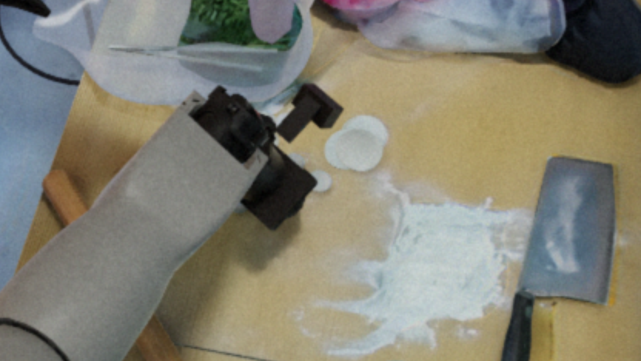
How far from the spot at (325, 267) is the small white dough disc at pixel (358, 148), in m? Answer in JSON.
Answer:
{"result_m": 0.15}
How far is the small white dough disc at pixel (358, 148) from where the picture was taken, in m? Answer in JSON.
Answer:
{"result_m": 1.51}
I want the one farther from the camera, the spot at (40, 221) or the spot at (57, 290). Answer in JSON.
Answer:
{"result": "spot at (40, 221)"}
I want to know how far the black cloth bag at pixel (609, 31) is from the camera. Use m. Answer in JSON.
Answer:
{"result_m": 1.57}
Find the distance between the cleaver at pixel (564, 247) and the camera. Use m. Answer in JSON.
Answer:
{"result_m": 1.45}
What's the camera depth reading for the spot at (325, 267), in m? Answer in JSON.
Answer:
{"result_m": 1.44}
